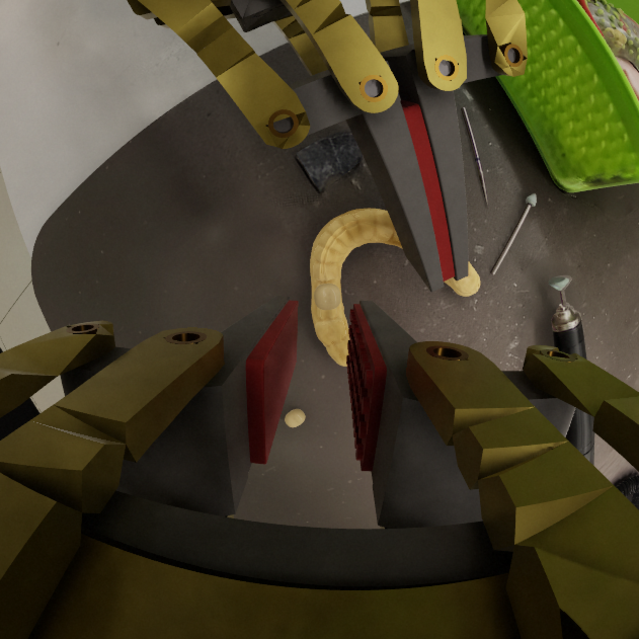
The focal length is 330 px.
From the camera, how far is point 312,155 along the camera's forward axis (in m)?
0.121

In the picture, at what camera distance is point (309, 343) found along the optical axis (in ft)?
0.464

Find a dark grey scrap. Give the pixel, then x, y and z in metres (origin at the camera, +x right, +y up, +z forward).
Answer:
[321,155], at (0.001, 0.066, 0.121)

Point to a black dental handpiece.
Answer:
(568, 320)

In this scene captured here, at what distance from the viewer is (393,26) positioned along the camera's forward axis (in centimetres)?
6.4

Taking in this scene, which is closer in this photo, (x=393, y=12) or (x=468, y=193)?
(x=393, y=12)

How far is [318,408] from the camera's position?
0.149m

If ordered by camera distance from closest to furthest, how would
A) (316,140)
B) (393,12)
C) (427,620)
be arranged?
(427,620), (393,12), (316,140)

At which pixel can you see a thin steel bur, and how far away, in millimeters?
[472,141], 116 millimeters

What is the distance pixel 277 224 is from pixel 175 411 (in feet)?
0.364

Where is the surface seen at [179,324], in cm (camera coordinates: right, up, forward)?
(-6.4, -0.2, 14.2)

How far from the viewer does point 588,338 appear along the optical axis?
13.6 centimetres

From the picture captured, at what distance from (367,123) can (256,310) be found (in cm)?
5.3

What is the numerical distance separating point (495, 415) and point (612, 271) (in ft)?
0.578

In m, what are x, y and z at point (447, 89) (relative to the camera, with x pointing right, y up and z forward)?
(0.028, 0.049, 0.055)

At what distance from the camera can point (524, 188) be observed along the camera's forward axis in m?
0.121

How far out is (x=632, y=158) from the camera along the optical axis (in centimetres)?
6.5

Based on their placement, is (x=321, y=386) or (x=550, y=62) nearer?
(x=550, y=62)

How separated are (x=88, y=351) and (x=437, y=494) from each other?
0.055 metres

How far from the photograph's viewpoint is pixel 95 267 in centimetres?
13.7
